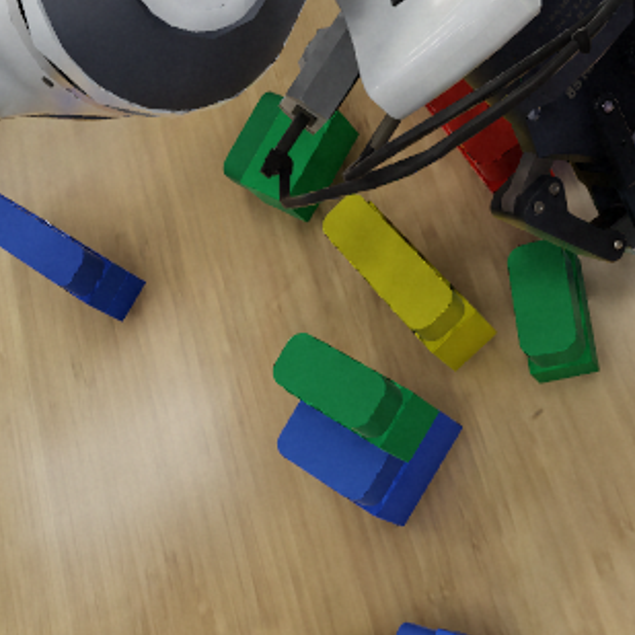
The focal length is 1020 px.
Q: Distance of the green block near [331, 385] from the lens? Say it as you would aloud.
A: forty-eight centimetres
Q: Say the depth of pixel [529, 60]. Say it as you would aloud.
A: thirty-five centimetres
Q: Tell me the depth offset from pixel [426, 130] to pixel [167, 227]. Say it as you would aloud.
A: thirty-three centimetres
Q: Which is closer: pixel [225, 192], pixel [455, 574]?
A: pixel [455, 574]
Q: is pixel [253, 572] closer than 100 centimetres to the camera
A: yes
Q: Please report the distance between the lens and pixel [75, 414]. Say it as you would aloud.
A: sixty-seven centimetres
Q: Checking: how far is pixel [529, 60] from the green block near [331, 385]? Say it as you would aloud.
A: nineteen centimetres
